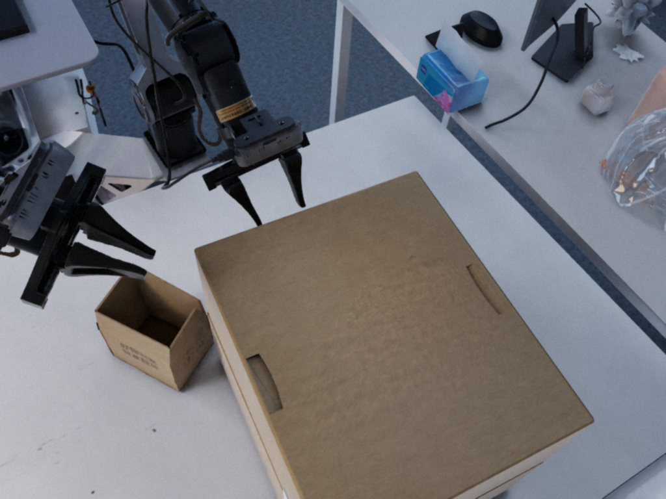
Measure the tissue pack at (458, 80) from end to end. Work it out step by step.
Physical size ≈ 13.4 cm
Opposite edges: (433, 50), (478, 102)
Apparent size = sqrt((478 - 433)^2 + (102 - 50)^2) = 69 px
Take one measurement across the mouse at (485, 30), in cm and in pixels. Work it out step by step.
Physical size ≈ 10.8 cm
Opposite edges: (462, 15), (502, 42)
Apparent size = sqrt((502 - 462)^2 + (42 - 15)^2) = 48 px
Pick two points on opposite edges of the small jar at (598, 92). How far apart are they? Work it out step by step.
Physical size ≈ 5.7 cm
Opposite edges: (590, 85), (611, 105)
Apparent size = sqrt((611 - 590)^2 + (105 - 85)^2) = 29 px
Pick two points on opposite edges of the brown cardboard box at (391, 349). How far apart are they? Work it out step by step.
Physical size ≈ 28.9 cm
Opposite edges: (249, 408), (510, 301)
Apparent size = sqrt((510 - 249)^2 + (408 - 301)^2) = 282 px
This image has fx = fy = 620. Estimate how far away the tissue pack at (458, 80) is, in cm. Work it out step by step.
Depth = focal length * physical size / apparent size = 620 * 13.4 / 69 = 120.4 cm
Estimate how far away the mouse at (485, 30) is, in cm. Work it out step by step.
Depth = focal length * physical size / apparent size = 620 * 10.8 / 48 = 139.5 cm
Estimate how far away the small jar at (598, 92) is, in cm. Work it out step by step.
Depth = focal length * physical size / apparent size = 620 * 5.7 / 29 = 121.9 cm
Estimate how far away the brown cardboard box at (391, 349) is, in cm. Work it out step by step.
Depth = focal length * physical size / apparent size = 620 * 28.9 / 282 = 63.5 cm
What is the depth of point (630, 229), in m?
1.073
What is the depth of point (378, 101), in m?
2.256
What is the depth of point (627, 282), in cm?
101.2
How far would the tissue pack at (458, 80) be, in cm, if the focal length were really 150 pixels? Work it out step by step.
Depth = focal length * physical size / apparent size = 150 * 13.4 / 69 = 29.1 cm
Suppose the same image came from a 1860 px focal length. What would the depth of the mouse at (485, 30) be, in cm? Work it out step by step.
Depth = focal length * physical size / apparent size = 1860 * 10.8 / 48 = 418.5 cm
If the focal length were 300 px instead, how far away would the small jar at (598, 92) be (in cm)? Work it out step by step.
Depth = focal length * physical size / apparent size = 300 * 5.7 / 29 = 59.0 cm
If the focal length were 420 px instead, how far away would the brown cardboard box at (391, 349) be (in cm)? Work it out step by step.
Depth = focal length * physical size / apparent size = 420 * 28.9 / 282 = 43.0 cm
